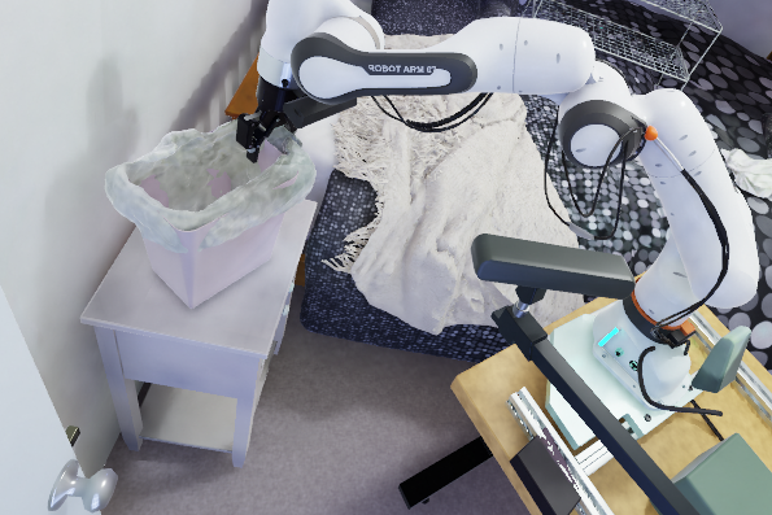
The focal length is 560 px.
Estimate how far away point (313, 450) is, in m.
1.591
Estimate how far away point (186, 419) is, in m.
1.457
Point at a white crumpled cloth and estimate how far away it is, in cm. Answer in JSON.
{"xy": [759, 178], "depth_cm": 175.1}
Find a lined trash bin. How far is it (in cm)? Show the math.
Pixel: (209, 213)
Endpoints: (144, 243), (302, 144)
Apparent size = √((302 - 144)² + (243 - 144)²) = 186 px
True size ≈ 31.5 cm
Depth = focal length × true size / apparent size = 560 × 31.5 / 186 = 94.8 cm
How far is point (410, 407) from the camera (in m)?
1.763
